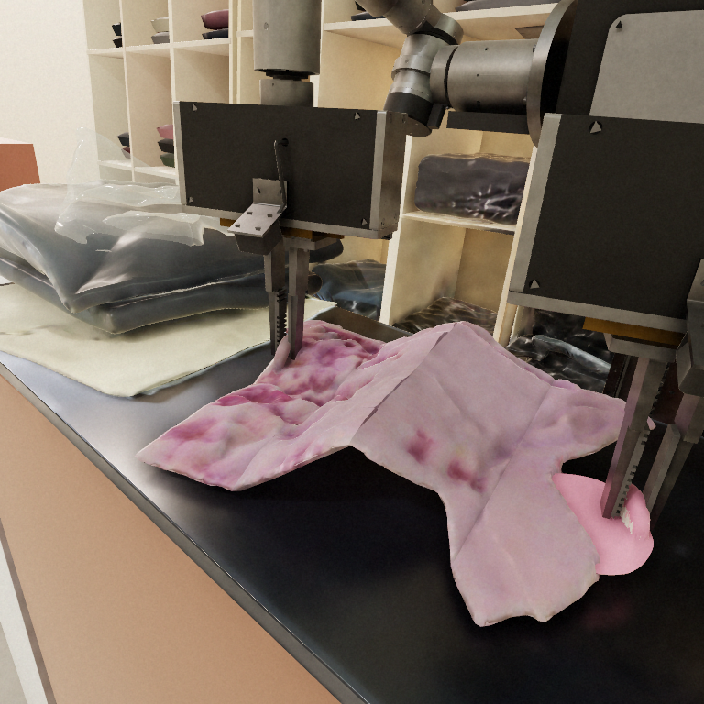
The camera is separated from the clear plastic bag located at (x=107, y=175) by 0.586 m.
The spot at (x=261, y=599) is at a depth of 0.240 m.
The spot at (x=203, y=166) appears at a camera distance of 0.371 m.
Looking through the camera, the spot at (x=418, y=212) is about 1.295 m away.
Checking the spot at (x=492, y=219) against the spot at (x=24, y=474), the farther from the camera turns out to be the spot at (x=492, y=219).
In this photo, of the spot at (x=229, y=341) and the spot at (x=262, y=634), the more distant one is the spot at (x=229, y=341).
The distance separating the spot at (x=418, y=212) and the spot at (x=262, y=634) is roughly 1.168 m.
